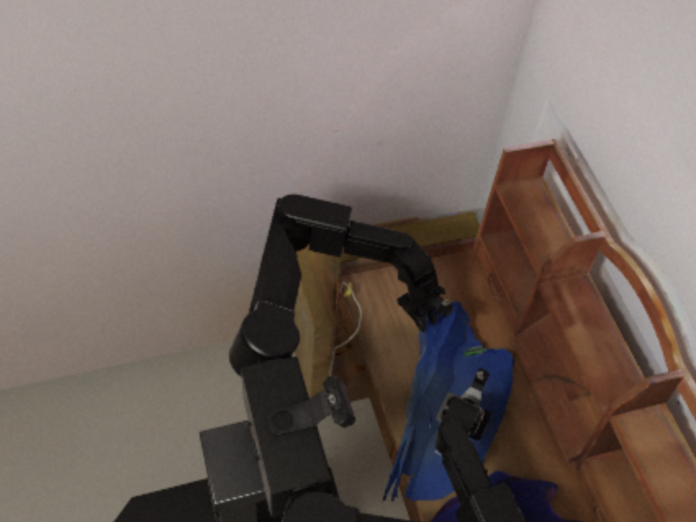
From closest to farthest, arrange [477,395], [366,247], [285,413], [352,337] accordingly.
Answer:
[285,413] → [477,395] → [366,247] → [352,337]

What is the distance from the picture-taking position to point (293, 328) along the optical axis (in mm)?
1811

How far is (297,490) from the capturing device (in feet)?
5.239

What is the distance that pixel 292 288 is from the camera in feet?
6.234

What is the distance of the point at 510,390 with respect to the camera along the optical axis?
2153mm

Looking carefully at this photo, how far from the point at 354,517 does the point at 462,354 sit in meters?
0.672

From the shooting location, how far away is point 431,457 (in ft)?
6.682

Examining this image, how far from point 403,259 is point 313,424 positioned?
0.520 metres

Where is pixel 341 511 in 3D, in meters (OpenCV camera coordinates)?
(-0.011, 0.440, 1.584)

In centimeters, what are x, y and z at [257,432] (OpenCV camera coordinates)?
(-16.4, 31.5, 165.2)

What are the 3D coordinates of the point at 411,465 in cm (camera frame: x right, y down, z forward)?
(14.4, 46.0, 201.7)

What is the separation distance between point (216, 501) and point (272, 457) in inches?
6.26

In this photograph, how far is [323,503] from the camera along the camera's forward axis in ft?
5.207

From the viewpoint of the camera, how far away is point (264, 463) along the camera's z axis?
1.618m

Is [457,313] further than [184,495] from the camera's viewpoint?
No

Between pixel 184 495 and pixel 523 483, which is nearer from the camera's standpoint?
pixel 523 483

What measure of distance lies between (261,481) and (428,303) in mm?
587

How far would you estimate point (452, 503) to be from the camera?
1.965 meters

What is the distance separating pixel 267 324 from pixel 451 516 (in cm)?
58.8

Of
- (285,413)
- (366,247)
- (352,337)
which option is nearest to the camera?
(285,413)

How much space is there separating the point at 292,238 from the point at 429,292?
0.344 meters

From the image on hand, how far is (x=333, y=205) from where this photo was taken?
205.4cm

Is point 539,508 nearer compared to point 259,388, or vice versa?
point 259,388
